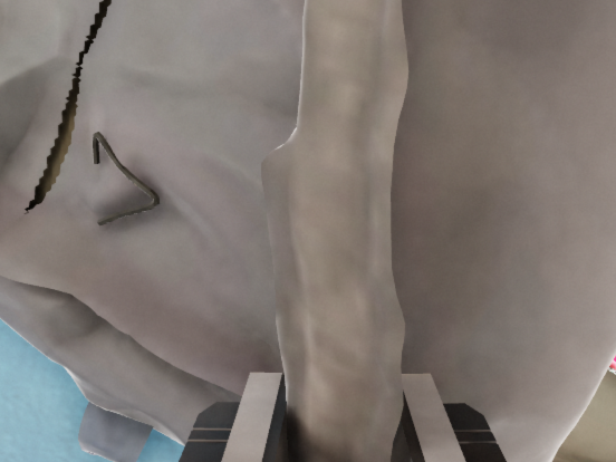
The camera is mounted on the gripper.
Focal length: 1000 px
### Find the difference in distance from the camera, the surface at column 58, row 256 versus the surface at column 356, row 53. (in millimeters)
Looks like 227 mm.

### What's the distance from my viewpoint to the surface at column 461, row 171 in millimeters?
Maybe 155 mm.

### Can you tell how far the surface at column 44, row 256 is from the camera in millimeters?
The surface at column 44, row 256 sits about 342 mm away.

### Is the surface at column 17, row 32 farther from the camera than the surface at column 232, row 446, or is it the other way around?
That would be the surface at column 17, row 32.

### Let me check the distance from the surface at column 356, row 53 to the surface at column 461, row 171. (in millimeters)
Around 44 mm.

